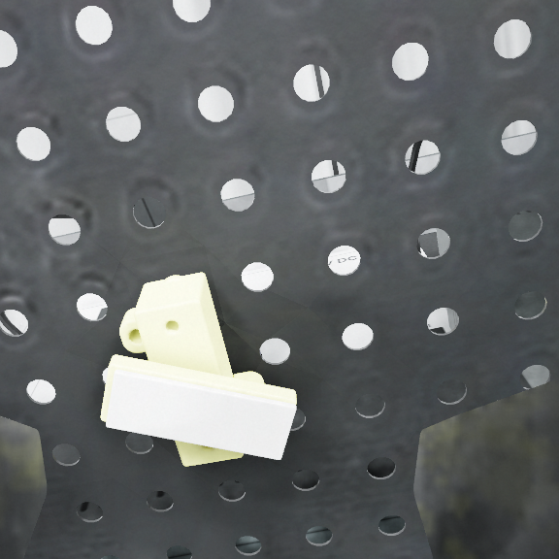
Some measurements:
wrist camera vertical offset from the gripper's centerline to the surface at (318, 462)
Use centimetres.
=> down by 2.9
Does the surface at (318, 462) appear on the left or right relative to the tool tip?
=> right
What's the planar correction from the current tool axis to the surface at (229, 149) (centimetres)?
=> left by 0.0, up by 3.7
Tell me the sideways distance I'd have to cover to line up with the yellow white block at (238, 410). Use centimetres.
=> right by 0.1
Relative to the hand, does the surface at (118, 211) fall on the left or right?
=> left
On the wrist camera, does the arm need to shift up or down to be pointed dead at the surface at (118, 211)?
=> up
